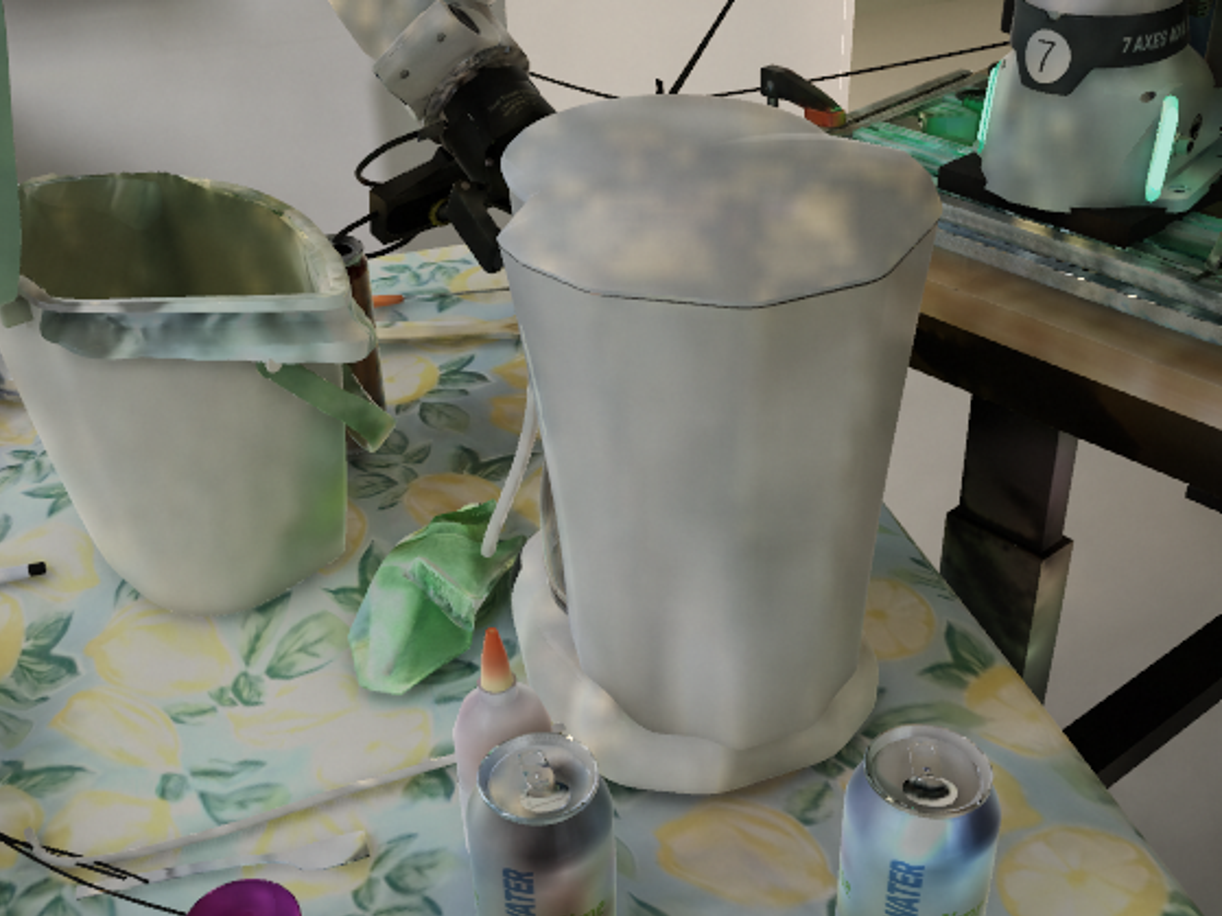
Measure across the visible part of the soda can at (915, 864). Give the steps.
Physical size ≈ 6.4 cm
Edge pixels: (839, 857), (992, 871)
Size in the image = √((992 − 839)² + (871 − 857)²) = 154 px
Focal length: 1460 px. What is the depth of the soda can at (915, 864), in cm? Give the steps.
Distance = focal length × physical size ÷ size in the image = 1460 × 6.4 ÷ 154 = 60.7 cm
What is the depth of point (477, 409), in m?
1.13
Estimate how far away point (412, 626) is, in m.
0.89
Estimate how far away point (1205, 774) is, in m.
1.79
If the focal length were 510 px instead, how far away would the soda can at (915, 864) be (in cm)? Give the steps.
Distance = focal length × physical size ÷ size in the image = 510 × 6.4 ÷ 154 = 21.2 cm
